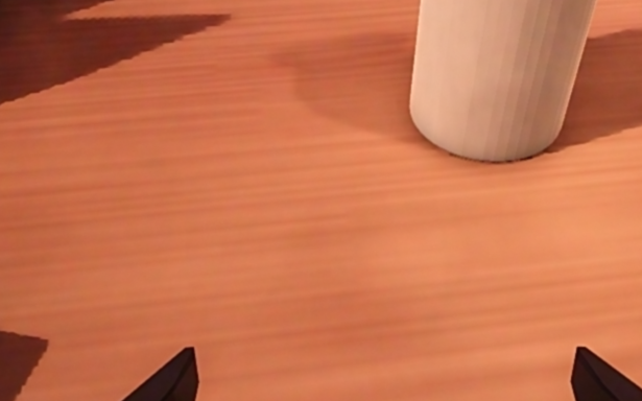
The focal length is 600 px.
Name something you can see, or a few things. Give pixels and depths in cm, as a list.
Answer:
- pale pump bottle (516, 22): 20.8 cm

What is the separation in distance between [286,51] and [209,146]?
0.081 meters

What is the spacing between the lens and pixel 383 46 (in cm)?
32.2

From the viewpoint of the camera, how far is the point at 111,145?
0.910ft

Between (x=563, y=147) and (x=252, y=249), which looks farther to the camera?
(x=563, y=147)

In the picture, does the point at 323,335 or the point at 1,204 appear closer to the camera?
the point at 323,335

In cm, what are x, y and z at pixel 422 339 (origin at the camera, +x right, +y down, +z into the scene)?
(3.5, 4.7, 20.2)

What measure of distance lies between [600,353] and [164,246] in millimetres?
163

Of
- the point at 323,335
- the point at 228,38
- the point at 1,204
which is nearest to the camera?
the point at 323,335

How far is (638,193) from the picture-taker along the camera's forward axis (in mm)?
242

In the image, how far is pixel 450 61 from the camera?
0.762 ft

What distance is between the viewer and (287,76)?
30.7 cm

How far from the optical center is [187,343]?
0.207 m

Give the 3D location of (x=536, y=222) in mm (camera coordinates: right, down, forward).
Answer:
(86, 9, 234)

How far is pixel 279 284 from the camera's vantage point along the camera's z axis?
8.71 inches

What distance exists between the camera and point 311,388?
19.3cm

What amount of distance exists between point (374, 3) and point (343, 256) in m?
0.188

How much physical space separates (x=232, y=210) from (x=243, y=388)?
78 millimetres
